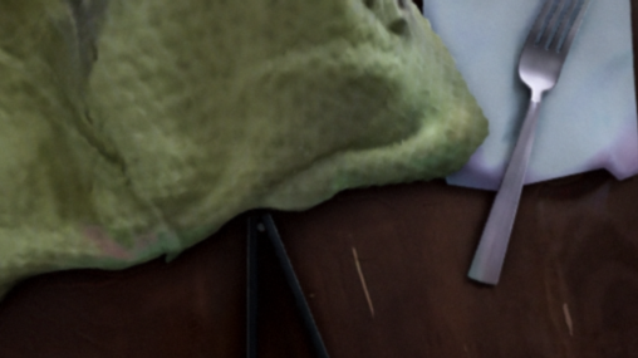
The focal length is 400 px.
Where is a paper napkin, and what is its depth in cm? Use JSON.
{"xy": [572, 130], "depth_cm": 25.3}
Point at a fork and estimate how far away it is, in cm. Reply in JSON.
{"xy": [497, 226], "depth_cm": 25.3}
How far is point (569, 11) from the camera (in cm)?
25.1
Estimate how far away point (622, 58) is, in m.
0.262
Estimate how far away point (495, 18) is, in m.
0.264
